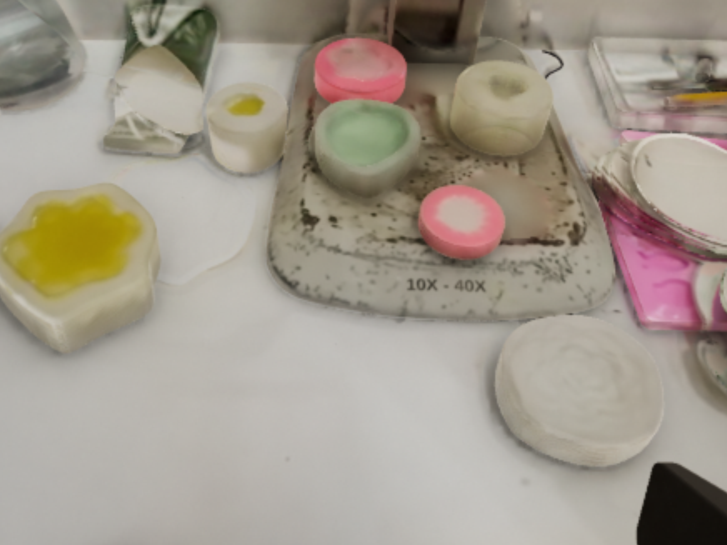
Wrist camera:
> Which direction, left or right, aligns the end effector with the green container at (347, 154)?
Right.
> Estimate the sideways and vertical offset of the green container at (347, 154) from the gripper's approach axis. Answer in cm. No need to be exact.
3cm right, 7cm down.
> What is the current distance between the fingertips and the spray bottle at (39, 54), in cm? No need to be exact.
44cm.
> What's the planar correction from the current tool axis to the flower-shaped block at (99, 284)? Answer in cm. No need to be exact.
10cm left, 11cm down.
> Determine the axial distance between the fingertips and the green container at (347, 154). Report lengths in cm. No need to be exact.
32cm.
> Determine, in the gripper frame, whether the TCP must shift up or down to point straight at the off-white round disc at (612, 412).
Down.
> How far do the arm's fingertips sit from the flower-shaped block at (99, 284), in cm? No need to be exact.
29cm.
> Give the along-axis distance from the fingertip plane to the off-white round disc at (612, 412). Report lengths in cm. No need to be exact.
19cm.
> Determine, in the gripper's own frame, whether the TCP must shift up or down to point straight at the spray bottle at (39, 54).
Down.
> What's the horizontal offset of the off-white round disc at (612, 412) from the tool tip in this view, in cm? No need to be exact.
14cm right.
